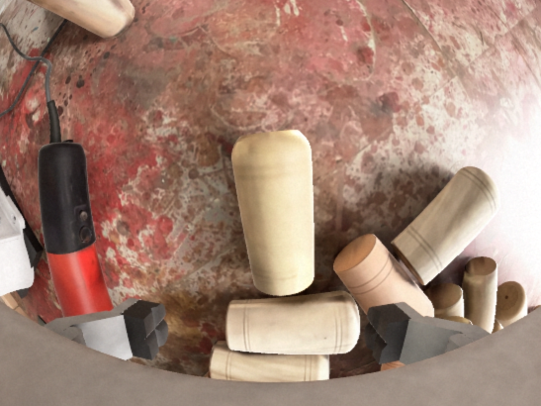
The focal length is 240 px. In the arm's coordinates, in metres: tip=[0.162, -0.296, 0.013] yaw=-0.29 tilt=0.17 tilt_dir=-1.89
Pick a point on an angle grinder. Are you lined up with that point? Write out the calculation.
Angle grinder: at (55, 166)
Where the gripper would land: (269, 240)
Gap right in the picture ≈ -0.215 m
Gap up in the picture ≈ 0.059 m
Picture right, in the arm's axes = (cos(yaw), sin(yaw)) = (cos(-0.29), sin(-0.29)) = (0.958, -0.286)
Picture up, in the arm's axes = (-sin(yaw), cos(yaw)) = (0.286, 0.958)
Move = gap right × picture right + gap up × picture up = -0.215 × (0.958, -0.286) + 0.059 × (0.286, 0.958) = (-0.189, 0.118) m
Target = tip + move = (0.162, -0.296) + (-0.189, 0.118) = (-0.027, -0.178) m
Length of the move = √((-0.189)² + 0.118²) = 0.223 m
Lined up (within 0.02 m)? 0.223 ≥ 0.02, so no
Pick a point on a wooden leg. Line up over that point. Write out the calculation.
Wooden leg: at (434, 247)
Where the gripper would land: (269, 240)
Gap right in the picture ≈ 0.150 m
Gap up in the picture ≈ -0.012 m
Picture right, in the arm's axes = (cos(yaw), sin(yaw)) = (cos(-0.29), sin(-0.29)) = (0.958, -0.286)
Picture up, in the arm's axes = (-sin(yaw), cos(yaw)) = (0.286, 0.958)
Move = gap right × picture right + gap up × picture up = 0.150 × (0.958, -0.286) + (-0.012) × (0.286, 0.958) = (0.140, -0.054) m
Target = tip + move = (0.162, -0.296) + (0.140, -0.054) = (0.302, -0.350) m
Length of the move = √(0.140² + (-0.054)²) = 0.150 m
Lined up before moving (within 0.02 m)? 0.150 ≥ 0.02, so no
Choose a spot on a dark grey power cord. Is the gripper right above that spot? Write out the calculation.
Dark grey power cord: at (47, 76)
Where the gripper would land: (269, 240)
Gap right in the picture ≈ -0.244 m
Gap up in the picture ≈ 0.160 m
Picture right, in the arm's axes = (cos(yaw), sin(yaw)) = (cos(-0.29), sin(-0.29)) = (0.958, -0.286)
Picture up, in the arm's axes = (-sin(yaw), cos(yaw)) = (0.286, 0.958)
Move = gap right × picture right + gap up × picture up = -0.244 × (0.958, -0.286) + 0.160 × (0.286, 0.958) = (-0.188, 0.223) m
Target = tip + move = (0.162, -0.296) + (-0.188, 0.223) = (-0.026, -0.073) m
Length of the move = √((-0.188)² + 0.223²) = 0.292 m
Lined up (within 0.02 m)? 0.292 ≥ 0.02, so no
